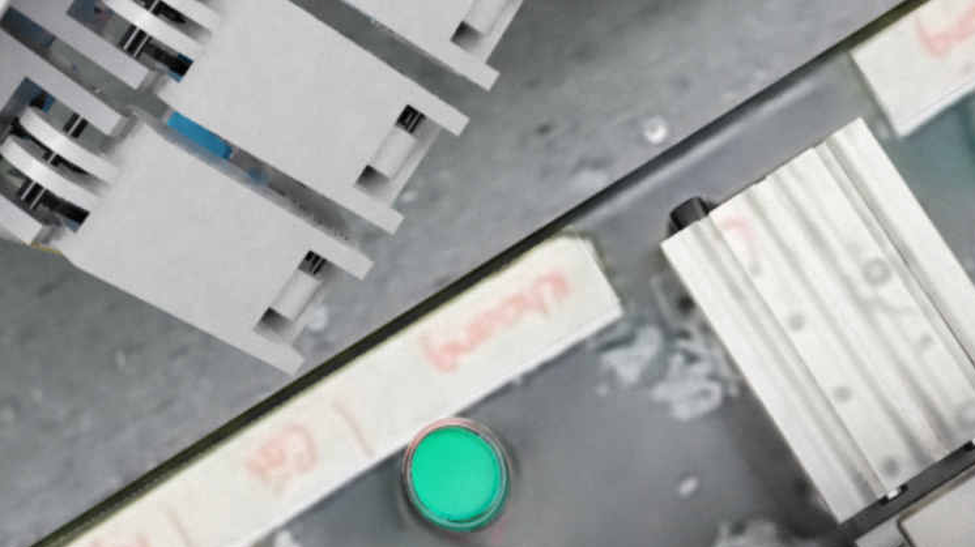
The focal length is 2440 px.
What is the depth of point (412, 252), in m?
0.69
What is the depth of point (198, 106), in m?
0.42
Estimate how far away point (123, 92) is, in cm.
71.0
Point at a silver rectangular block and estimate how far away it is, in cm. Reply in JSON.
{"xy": [826, 283], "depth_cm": 58.0}
